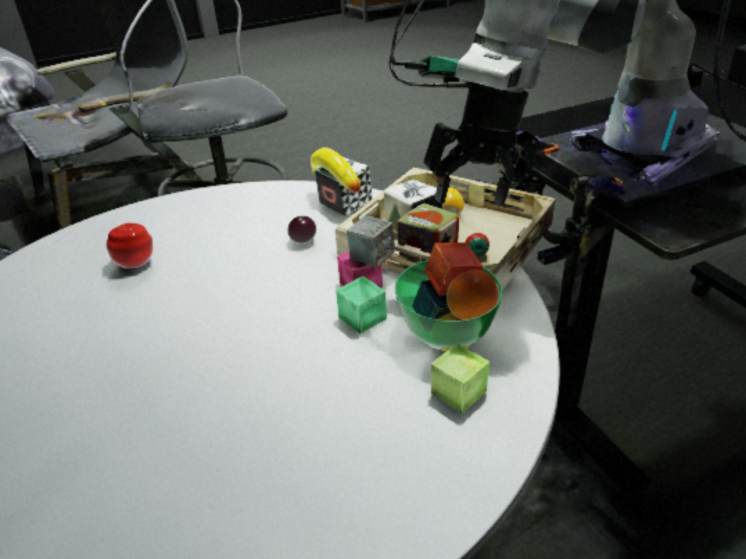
Judging by the image, how wide do you think the grey block at [373, 232] is? [inches] Number only.
=> 3.0
How much distance separates the camera from the toy banana at [334, 168]? [inches] Number only.
=> 45.4
I'm wondering how far the green block at [359, 308] is from the light green block at [458, 371]. [inches] Number only.
=> 7.5
